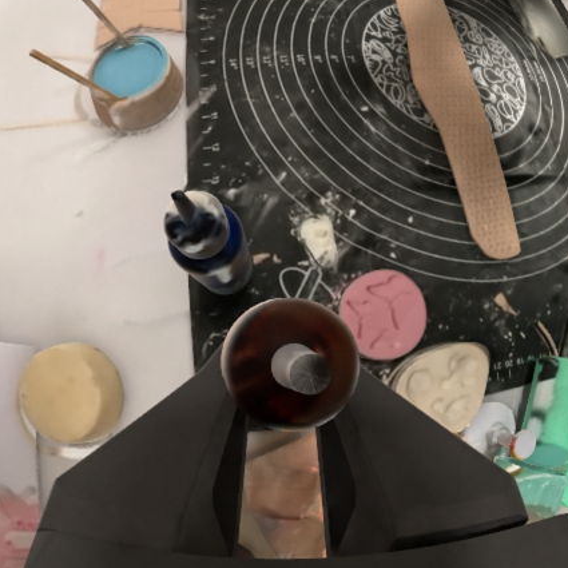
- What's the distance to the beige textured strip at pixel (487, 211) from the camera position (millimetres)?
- 252 millimetres
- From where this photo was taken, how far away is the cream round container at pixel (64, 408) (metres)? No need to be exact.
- 0.20 metres
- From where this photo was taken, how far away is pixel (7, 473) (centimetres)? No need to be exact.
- 20 centimetres
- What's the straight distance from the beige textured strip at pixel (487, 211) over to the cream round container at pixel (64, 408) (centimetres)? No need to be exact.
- 29 centimetres
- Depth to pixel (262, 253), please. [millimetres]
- 247 millimetres
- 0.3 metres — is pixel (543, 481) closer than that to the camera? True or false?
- true
